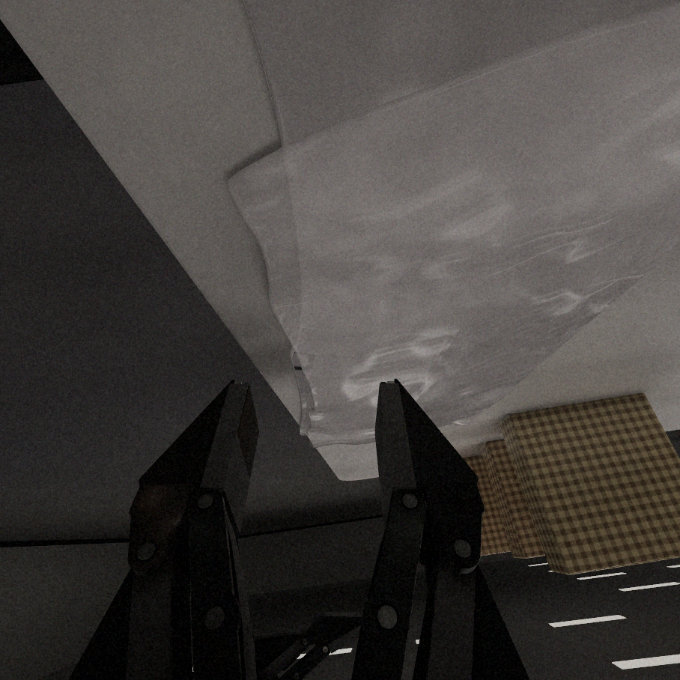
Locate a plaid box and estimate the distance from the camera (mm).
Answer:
(647, 503), 255 mm

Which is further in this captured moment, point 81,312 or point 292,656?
point 81,312

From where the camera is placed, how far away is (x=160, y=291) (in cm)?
136.1

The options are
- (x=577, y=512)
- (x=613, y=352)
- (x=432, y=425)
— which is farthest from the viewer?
(x=577, y=512)

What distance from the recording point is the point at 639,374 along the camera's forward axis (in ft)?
0.809

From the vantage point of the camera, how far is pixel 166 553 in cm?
8.8

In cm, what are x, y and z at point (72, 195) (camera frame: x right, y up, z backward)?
(-68.6, 36.9, -96.8)

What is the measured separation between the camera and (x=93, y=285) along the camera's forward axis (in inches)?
50.55

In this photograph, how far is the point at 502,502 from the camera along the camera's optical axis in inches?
14.07

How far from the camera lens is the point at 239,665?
72mm

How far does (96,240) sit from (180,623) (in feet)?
4.197

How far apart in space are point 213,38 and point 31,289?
5.163 ft

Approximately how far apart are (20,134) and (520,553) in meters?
1.160

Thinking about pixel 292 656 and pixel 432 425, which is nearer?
pixel 432 425

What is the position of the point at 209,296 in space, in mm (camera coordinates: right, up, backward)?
(-38, 13, -110)

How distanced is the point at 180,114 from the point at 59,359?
2029mm

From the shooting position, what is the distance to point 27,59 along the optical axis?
1.701ft

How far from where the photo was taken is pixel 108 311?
1426 mm
